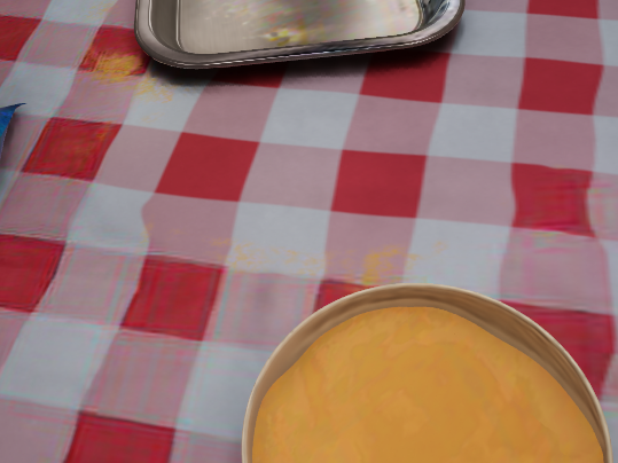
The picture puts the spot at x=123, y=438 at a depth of 327 mm.
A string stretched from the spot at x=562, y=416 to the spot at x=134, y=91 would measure 301 mm.
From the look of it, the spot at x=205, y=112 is 442 mm from the camera.
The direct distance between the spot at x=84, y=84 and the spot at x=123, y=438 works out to 225 mm.
